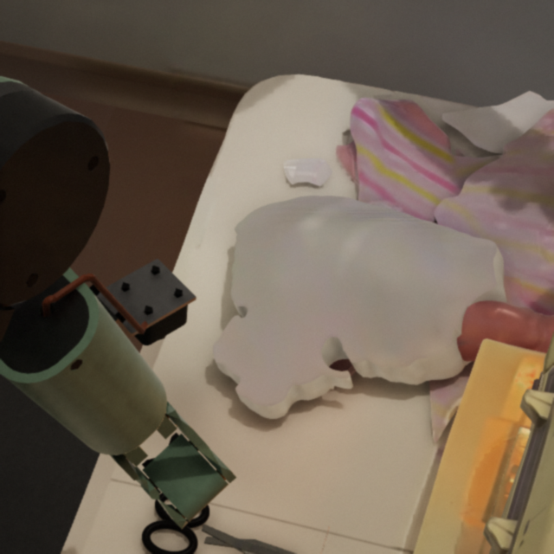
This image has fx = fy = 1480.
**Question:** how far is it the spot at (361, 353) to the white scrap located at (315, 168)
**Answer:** about 17.8 centimeters

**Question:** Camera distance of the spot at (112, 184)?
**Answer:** about 198.3 centimeters

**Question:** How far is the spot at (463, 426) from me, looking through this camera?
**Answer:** about 81.5 centimeters

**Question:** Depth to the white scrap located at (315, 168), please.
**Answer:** about 102.2 centimeters

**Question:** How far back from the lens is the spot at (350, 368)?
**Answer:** about 91.3 centimeters

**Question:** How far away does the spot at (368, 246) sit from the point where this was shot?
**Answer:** about 91.3 centimeters

